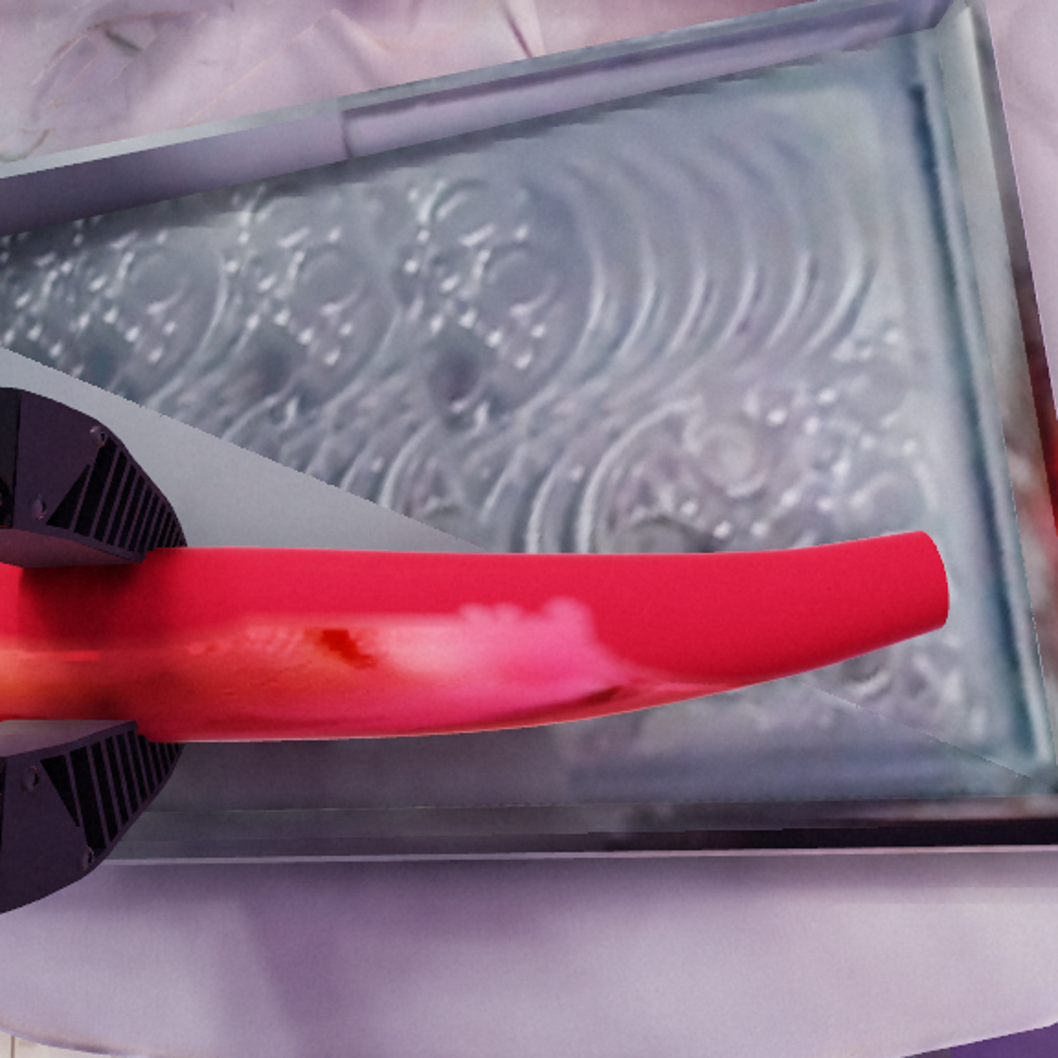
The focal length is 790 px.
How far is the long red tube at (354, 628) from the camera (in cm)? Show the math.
Physical size ≈ 3.6 cm
Endpoints: (352, 549), (357, 738)
Apparent size = √((357 − 352)² + (738 − 549)²) = 189 px
Depth = focal length × physical size / apparent size = 790 × 3.6 / 189 = 15.0 cm
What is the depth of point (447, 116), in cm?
20.2
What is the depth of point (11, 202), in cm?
21.5
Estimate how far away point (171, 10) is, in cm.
23.8
